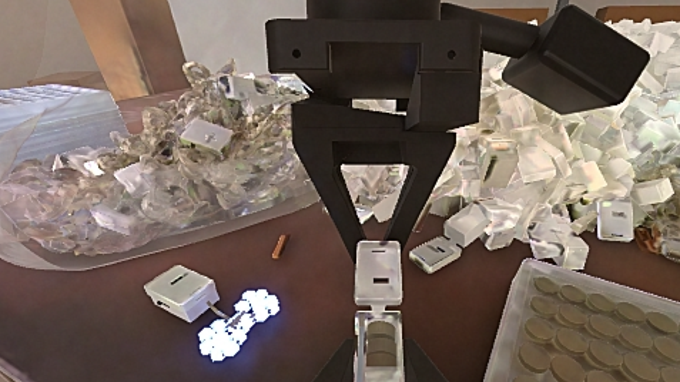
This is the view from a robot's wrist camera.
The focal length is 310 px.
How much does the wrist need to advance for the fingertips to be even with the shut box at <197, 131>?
approximately 4.8 in
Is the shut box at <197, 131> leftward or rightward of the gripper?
left
